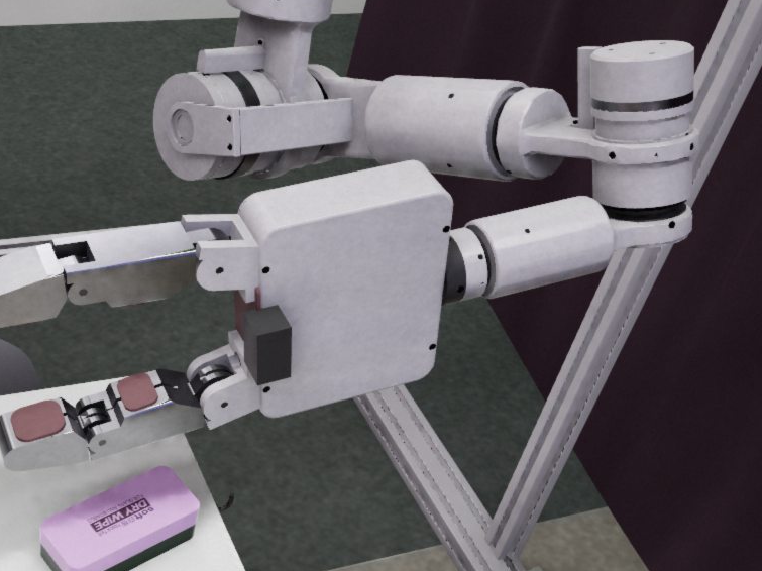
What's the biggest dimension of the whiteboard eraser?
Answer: About 0.112 m
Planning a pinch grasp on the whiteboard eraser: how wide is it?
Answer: About 0.057 m
